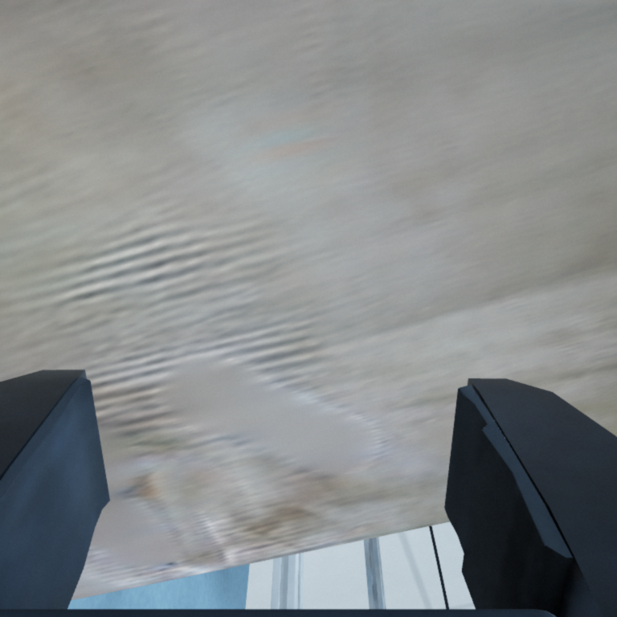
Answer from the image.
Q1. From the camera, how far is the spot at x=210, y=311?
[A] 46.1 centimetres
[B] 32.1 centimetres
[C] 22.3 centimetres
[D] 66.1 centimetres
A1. [C] 22.3 centimetres

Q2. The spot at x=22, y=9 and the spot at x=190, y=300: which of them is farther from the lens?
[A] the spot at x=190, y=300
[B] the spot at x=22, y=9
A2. [A] the spot at x=190, y=300

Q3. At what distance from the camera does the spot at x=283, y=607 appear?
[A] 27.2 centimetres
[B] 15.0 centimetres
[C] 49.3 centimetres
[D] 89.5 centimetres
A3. [C] 49.3 centimetres

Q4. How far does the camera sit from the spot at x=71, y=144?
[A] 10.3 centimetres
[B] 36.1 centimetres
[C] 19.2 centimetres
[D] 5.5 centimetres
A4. [C] 19.2 centimetres

